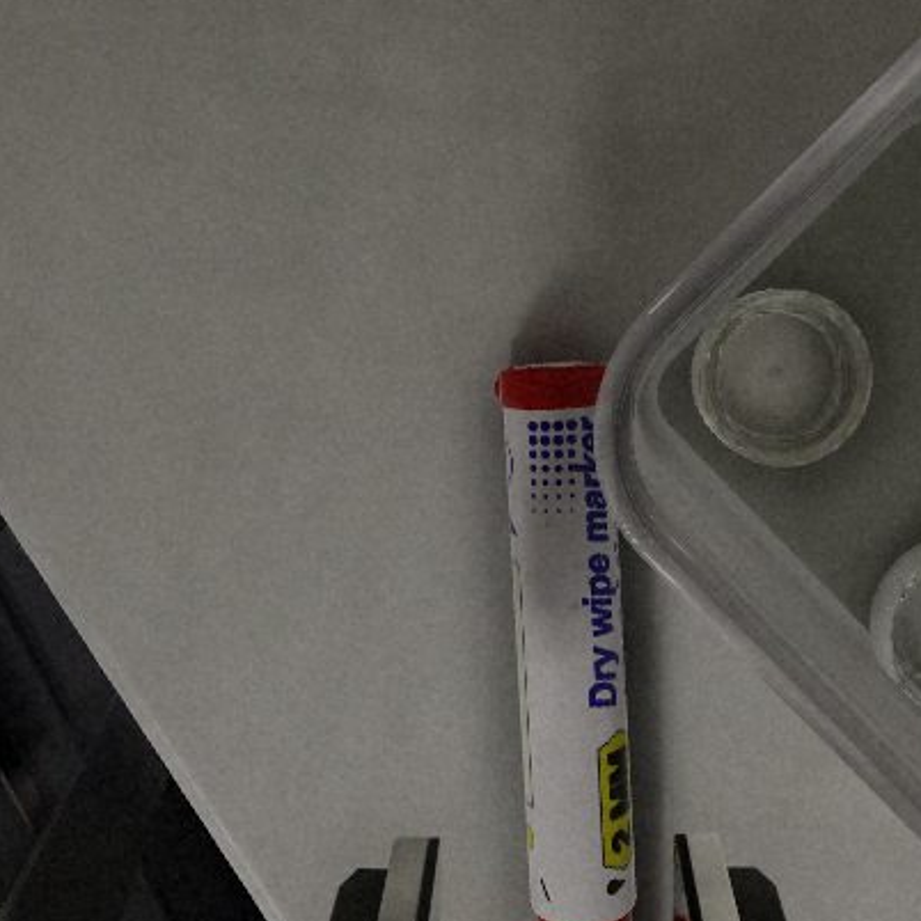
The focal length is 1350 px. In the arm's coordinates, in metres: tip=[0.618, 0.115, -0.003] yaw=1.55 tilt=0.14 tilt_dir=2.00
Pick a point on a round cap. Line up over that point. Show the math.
Round cap: pixel (780, 351)
Going straight down, the gripper lands at: (516, 747)
Error right in the image ~ 0.048 m
Error up in the image ~ 0.073 m
Image right, in the arm's axes = (cos(yaw), sin(yaw)) = (cos(1.55), sin(1.55)) = (0.021, 1.000)
Image up, in the arm's axes = (-sin(yaw), cos(yaw)) = (-1.000, 0.021)
Move = error right * image right + error up * image up = 0.048 * (0.021, 1.000) + 0.073 * (-1.000, 0.021) = (-0.072, 0.050) m
Goal = tip + move = (0.618, 0.115) + (-0.072, 0.050) = (0.546, 0.165) m
Distance to move = sqrt((-0.072)**2 + 0.050**2) = 0.088 m
Lined up already (within 0.02 m)? 0.088 >= 0.02, so no
